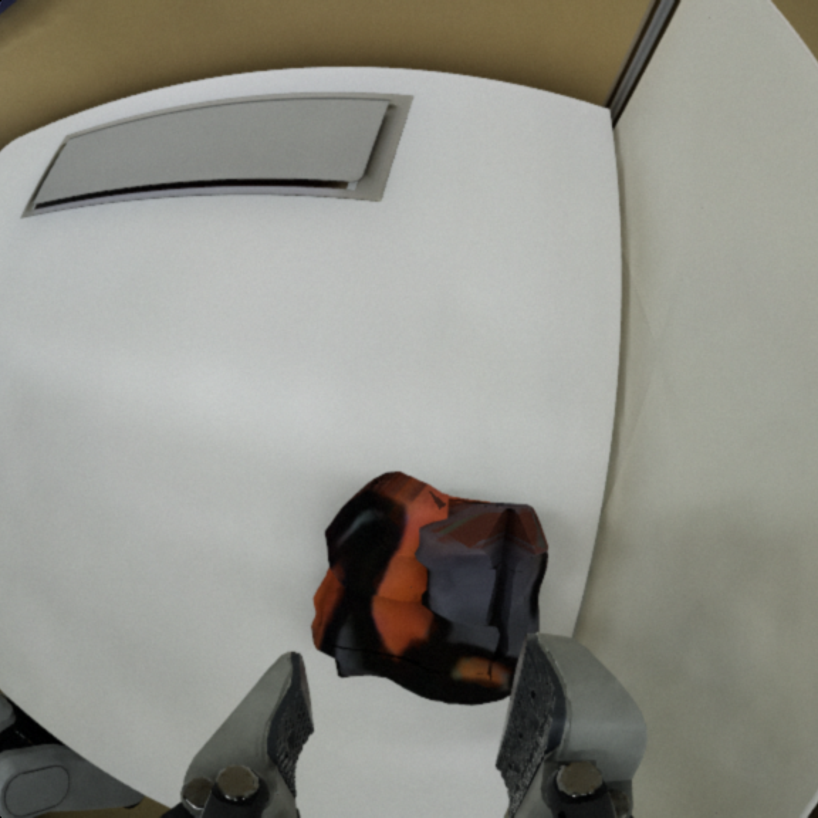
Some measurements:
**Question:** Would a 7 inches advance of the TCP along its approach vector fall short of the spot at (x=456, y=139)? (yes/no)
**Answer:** Yes

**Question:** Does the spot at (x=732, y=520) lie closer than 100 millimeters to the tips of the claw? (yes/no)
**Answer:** No

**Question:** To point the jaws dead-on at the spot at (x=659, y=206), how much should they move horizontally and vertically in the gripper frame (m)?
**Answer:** Shift 0.179 meters to the right and 0.182 meters up.

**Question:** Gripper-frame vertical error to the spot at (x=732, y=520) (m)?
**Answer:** The gripper should go 0.013 meters up.

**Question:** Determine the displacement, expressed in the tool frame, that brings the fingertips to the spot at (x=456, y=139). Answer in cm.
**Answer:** The fingertips will meet the spot at (x=456, y=139) after a gripper-frame move of 3.3 centimeters to the right, 24.9 centimeters up and 26.1 centimeters forward.

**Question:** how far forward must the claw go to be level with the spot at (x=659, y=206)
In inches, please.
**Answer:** The spot at (x=659, y=206) is 7.3 inches ahead.

